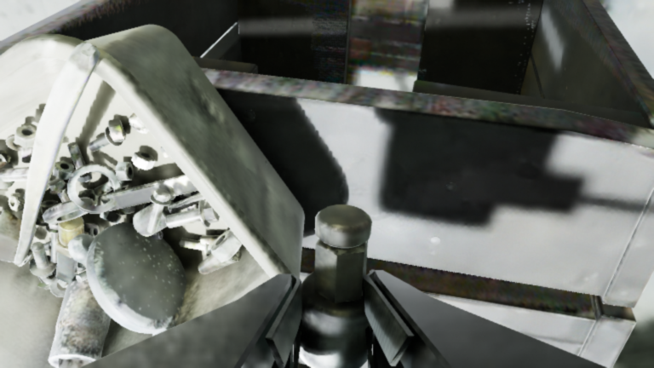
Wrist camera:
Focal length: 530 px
> What's the spatial distance between point (417, 200) and the thick grey disc located at (134, 260)? Roughly is fine. Reply in plain English.
It's about 13 cm.
> What's the spatial distance between point (185, 204) and point (414, 170)? Roughly is fine. Reply in plain English.
It's about 10 cm.
> What's the spatial distance between point (163, 268) and point (576, 44)? Roughly is fine. Reply in plain English.
It's about 28 cm.
> What's the spatial distance between point (433, 71) and point (79, 145)? Roughly is fine. Reply in plain English.
It's about 34 cm.
> Range to the thick grey disc located at (134, 260)? Roughly is fine. Reply in plain English.
Its depth is about 24 cm.
